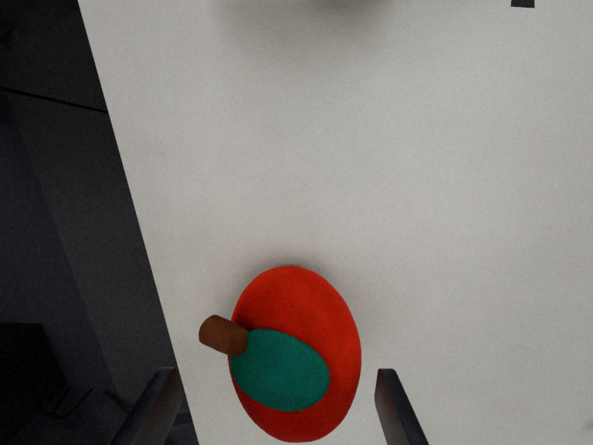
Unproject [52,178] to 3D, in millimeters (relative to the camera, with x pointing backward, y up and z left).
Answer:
(-960, 184, 1032)

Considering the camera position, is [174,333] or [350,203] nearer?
[350,203]

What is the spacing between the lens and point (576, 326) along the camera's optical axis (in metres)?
0.147

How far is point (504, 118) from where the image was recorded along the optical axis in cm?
11.4

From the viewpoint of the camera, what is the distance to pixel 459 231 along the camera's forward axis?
132 millimetres

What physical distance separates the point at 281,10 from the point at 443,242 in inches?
5.82

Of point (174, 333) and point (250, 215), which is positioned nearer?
point (250, 215)

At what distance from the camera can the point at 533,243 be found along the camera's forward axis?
0.132 m

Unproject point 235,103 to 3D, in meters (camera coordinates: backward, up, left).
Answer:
(-0.119, 0.062, 0.032)

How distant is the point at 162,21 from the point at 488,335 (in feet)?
0.864

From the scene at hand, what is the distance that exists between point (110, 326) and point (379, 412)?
155.9cm

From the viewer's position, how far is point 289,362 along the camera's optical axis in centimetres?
8.9

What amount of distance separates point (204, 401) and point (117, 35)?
0.830 feet

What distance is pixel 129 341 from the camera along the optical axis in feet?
3.989

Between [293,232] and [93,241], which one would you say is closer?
[293,232]

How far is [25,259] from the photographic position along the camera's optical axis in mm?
1093

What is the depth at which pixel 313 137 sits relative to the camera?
121mm
